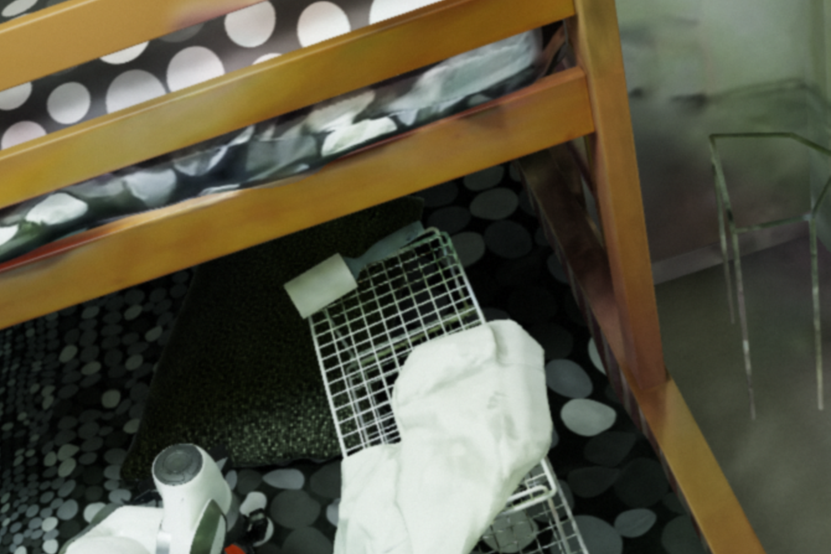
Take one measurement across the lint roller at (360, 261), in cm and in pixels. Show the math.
Actual size ≈ 23.3 cm
Endpoints: (292, 302), (422, 225)
Size in the image = √((422 − 292)² + (302 − 225)²) = 151 px
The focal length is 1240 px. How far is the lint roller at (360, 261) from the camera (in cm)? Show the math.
Distance = focal length × actual size / size in the image = 1240 × 23.3 / 151 = 191.3 cm
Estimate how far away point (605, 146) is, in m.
1.570
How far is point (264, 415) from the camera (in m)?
2.113
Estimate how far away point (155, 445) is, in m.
2.184
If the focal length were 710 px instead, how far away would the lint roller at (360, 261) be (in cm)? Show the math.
Distance = focal length × actual size / size in the image = 710 × 23.3 / 151 = 109.6 cm
